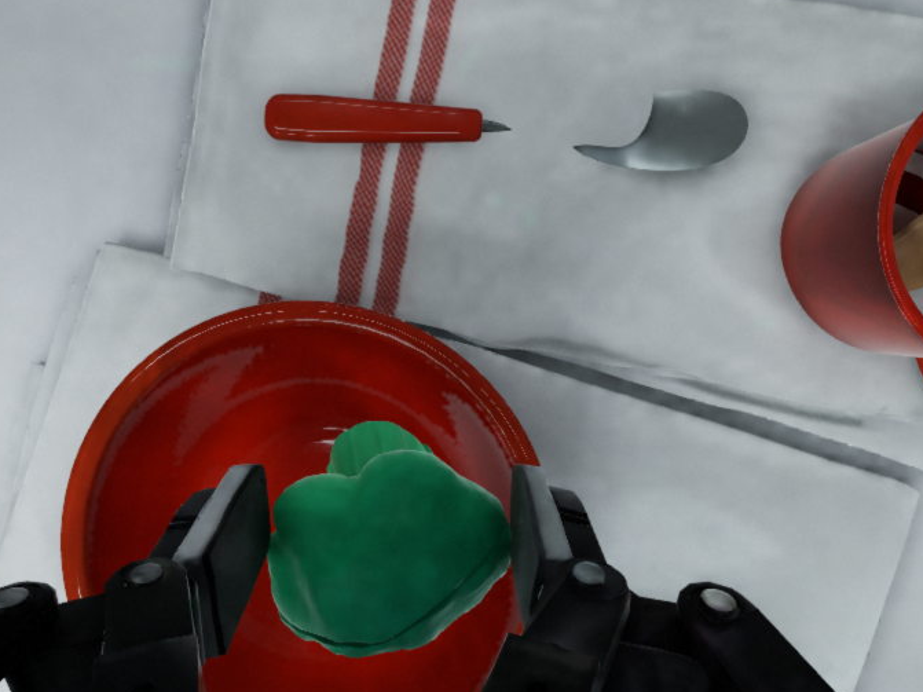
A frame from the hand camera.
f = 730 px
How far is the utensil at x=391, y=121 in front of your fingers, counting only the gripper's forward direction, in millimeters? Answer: 144
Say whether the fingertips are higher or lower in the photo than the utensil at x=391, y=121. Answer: lower
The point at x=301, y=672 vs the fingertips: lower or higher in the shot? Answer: lower
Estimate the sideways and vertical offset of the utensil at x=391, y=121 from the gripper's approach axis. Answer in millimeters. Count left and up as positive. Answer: [8, 77]
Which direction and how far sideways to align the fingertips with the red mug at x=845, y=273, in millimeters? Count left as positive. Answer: -139
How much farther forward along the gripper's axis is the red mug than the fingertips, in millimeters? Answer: 83
